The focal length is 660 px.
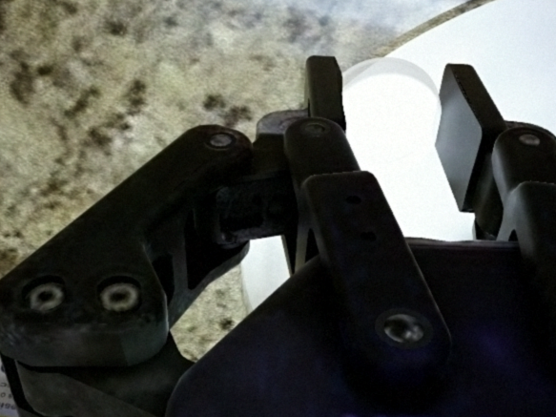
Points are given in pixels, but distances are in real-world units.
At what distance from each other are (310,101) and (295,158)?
0.101 feet

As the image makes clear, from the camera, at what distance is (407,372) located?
76 millimetres

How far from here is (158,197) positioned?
0.351ft

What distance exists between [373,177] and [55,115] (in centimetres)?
20.5

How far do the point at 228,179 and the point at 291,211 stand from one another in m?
0.018

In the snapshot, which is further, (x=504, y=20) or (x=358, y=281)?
(x=504, y=20)

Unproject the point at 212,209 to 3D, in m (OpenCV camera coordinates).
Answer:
(-0.013, 0.000, 0.126)

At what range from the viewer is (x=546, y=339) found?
8.5cm

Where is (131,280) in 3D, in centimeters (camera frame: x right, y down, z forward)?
(-2.0, 1.0, 9.1)

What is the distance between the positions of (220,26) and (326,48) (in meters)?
0.042

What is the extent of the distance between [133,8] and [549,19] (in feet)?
0.796

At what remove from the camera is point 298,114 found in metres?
0.144

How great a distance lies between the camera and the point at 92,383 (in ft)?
0.285

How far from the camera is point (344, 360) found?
84mm

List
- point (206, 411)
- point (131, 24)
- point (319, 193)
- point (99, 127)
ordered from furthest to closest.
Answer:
point (99, 127), point (131, 24), point (319, 193), point (206, 411)

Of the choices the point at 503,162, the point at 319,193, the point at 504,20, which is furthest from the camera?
the point at 504,20

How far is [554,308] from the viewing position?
0.279 ft

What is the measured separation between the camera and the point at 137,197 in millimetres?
107

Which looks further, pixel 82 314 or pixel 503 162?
pixel 503 162

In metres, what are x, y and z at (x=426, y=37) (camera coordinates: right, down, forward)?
(0.083, -0.096, 0.367)

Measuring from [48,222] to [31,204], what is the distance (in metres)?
0.012

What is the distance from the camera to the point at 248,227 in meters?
0.130

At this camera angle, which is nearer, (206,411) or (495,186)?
(206,411)
